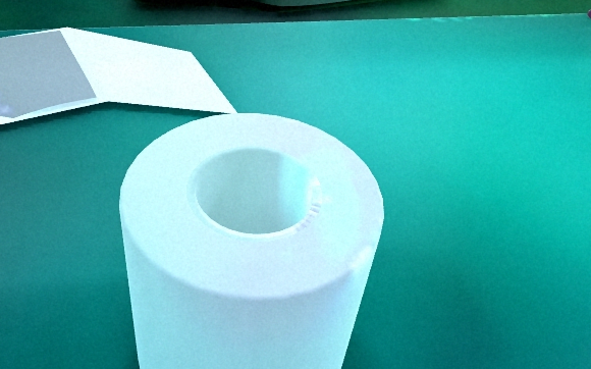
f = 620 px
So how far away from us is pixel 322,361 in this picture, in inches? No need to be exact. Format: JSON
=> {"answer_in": 6}
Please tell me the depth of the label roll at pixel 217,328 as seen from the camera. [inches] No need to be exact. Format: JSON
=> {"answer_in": 5}
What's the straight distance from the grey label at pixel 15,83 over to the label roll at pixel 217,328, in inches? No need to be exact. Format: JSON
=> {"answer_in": 7}
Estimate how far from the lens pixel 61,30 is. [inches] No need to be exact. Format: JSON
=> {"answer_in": 11}
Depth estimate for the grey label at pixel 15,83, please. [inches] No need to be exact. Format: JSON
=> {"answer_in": 10}
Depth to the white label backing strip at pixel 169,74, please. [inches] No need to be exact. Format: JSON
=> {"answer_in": 11}
